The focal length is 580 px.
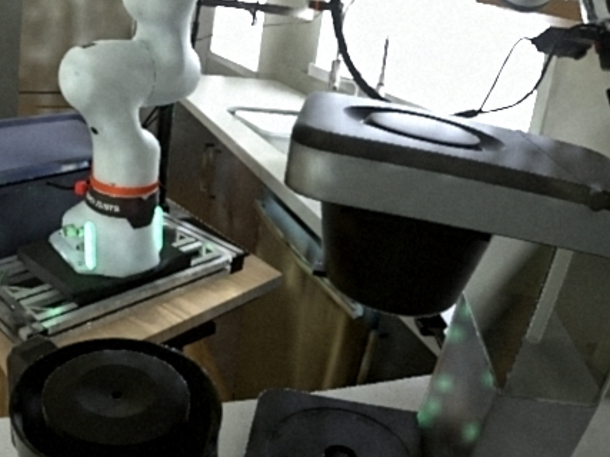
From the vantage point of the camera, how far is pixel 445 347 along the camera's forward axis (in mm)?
533

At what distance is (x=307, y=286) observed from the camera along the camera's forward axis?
4.099ft

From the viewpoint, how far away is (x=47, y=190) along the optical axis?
991mm

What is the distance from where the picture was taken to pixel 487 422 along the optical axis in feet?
1.24

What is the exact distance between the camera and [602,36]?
2.123 feet

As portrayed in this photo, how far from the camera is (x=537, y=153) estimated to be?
0.38 meters

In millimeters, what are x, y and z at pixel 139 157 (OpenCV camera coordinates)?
(-259, -112, 880)

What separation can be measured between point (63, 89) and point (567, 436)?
0.77 metres

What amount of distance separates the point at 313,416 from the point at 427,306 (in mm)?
226

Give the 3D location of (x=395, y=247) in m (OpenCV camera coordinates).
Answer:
(0.056, 0.012, 0.358)

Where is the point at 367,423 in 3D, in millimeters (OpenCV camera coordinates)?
(65, 194, 554)

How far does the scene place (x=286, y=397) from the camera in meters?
0.57

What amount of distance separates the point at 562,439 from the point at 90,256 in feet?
2.53

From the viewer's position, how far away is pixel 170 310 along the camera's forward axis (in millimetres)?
984

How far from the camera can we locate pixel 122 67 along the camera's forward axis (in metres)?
0.79
